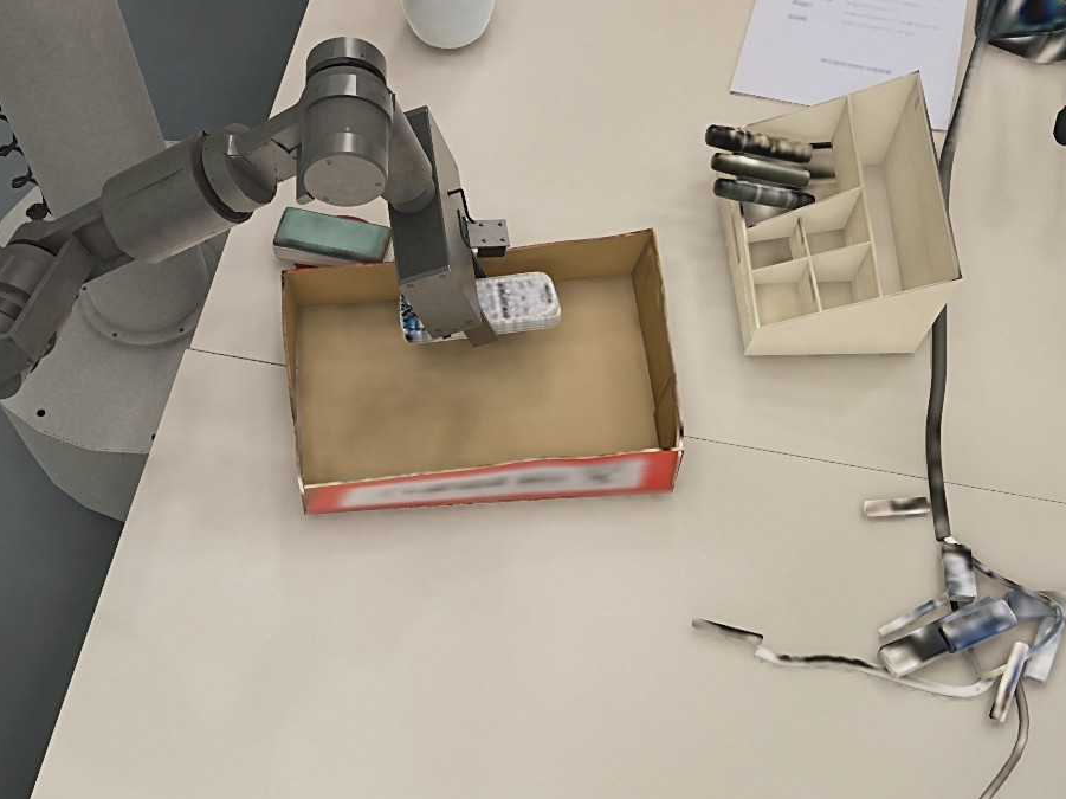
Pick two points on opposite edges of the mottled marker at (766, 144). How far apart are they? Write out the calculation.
Actual size ≈ 10.7 cm
Opposite edges: (705, 134), (812, 153)
Apparent size = √((812 − 705)² + (153 − 134)²) = 109 px
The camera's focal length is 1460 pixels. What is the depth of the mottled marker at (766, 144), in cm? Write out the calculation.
Distance from the camera = focal length × actual size ÷ apparent size = 1460 × 10.7 ÷ 109 = 143.3 cm
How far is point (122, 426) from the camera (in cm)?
189.9
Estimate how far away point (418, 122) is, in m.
1.181
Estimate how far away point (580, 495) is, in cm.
129.0
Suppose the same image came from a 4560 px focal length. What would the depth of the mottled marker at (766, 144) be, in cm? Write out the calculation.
Distance from the camera = focal length × actual size ÷ apparent size = 4560 × 10.7 ÷ 109 = 447.6 cm
